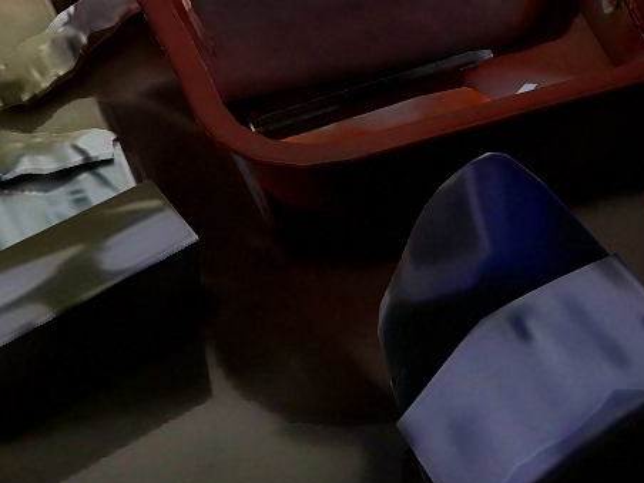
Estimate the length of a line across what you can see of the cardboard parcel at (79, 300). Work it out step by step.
Actual span ≈ 7.7 cm
Endpoints: (41, 230), (118, 370)
Span in the image = √((118 - 41)² + (370 - 230)²) = 160 px
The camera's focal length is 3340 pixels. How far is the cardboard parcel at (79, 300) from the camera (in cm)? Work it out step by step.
Distance = focal length × actual span / span in the image = 3340 × 7.7 / 160 = 160.7 cm
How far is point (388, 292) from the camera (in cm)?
158.5
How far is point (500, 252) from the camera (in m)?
1.528
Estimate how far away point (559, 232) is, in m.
1.525
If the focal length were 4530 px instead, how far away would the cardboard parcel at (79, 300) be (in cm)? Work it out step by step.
Distance = focal length × actual span / span in the image = 4530 × 7.7 / 160 = 218.0 cm
